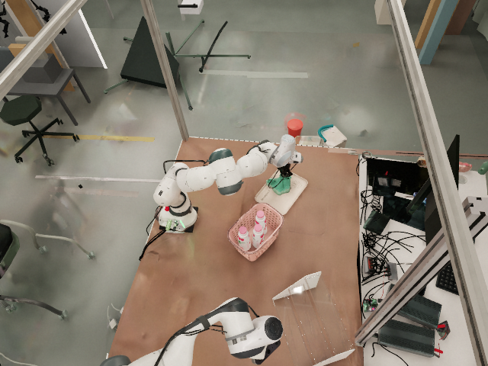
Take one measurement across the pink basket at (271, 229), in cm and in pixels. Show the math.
Actual span ~ 30.6 cm
Opposite edges: (236, 250), (276, 210)
Span in the image = sqrt((276 - 236)**2 + (250 - 210)**2) = 57 px
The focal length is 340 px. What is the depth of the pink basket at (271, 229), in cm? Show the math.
Depth = focal length * actual span / span in the image = 340 * 30.6 / 57 = 182.5 cm
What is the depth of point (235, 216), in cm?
202.8
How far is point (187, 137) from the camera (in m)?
2.38
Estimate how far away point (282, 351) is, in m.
1.59
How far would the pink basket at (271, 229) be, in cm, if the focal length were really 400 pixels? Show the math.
Depth = focal length * actual span / span in the image = 400 * 30.6 / 57 = 214.7 cm
